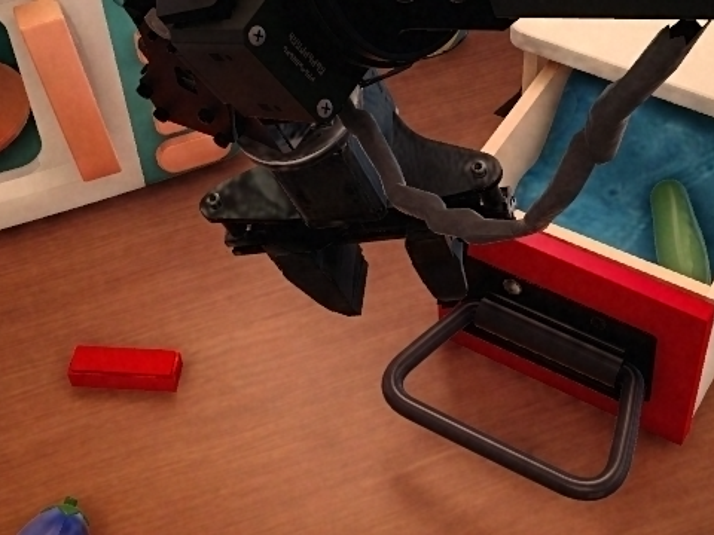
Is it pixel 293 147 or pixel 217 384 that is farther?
pixel 217 384

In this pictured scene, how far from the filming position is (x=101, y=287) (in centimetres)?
60.0

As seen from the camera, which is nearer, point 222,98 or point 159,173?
point 222,98

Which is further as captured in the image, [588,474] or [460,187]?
[588,474]

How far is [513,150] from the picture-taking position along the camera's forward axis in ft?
1.786

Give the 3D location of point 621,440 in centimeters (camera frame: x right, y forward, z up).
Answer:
(10.0, 48.3, -6.5)

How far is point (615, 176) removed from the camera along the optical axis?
0.562 m

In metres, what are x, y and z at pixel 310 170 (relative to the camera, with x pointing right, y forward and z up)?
(-0.014, 0.381, 0.029)

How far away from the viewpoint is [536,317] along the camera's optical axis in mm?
513

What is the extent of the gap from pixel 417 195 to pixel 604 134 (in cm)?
6.7

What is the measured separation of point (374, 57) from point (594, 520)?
0.301 m

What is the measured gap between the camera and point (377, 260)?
23.70 inches

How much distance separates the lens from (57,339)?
22.91 inches

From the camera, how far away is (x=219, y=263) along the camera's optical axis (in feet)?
1.988

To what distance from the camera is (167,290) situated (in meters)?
0.597

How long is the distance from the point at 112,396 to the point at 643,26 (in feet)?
0.917

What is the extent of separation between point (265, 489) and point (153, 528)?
48 mm

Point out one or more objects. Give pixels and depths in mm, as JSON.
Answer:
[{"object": "red toy brick", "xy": [158, 367], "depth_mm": 554}, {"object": "drawer", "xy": [664, 330], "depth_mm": 482}]
